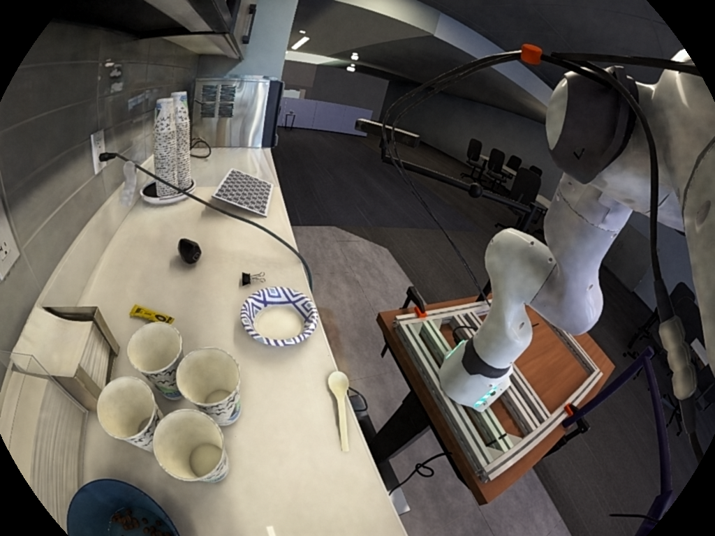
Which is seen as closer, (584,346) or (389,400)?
(584,346)

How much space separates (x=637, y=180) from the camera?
0.115m

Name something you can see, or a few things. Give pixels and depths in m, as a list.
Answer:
- paper cup [154,351]: 0.333 m
- patterned paper dish [284,312]: 0.554 m

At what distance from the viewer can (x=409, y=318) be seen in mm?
774

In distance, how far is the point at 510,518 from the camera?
0.798m

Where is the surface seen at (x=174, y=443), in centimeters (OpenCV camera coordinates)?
(-23.2, 22.2, 23.7)

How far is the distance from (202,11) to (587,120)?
0.707 metres

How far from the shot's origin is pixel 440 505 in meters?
0.878

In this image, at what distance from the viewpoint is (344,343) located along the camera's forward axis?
1.589 meters

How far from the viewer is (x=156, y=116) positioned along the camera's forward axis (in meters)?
0.616

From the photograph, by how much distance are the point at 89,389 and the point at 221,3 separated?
79.2 centimetres

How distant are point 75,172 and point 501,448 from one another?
1.190 meters

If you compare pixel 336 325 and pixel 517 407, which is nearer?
pixel 517 407

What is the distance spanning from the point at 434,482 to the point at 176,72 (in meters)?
2.457

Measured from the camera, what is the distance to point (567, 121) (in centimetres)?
13.5

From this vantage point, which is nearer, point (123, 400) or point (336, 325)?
point (123, 400)

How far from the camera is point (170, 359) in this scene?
0.361 meters

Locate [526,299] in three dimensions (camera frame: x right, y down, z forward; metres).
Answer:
(0.293, 0.055, 0.405)
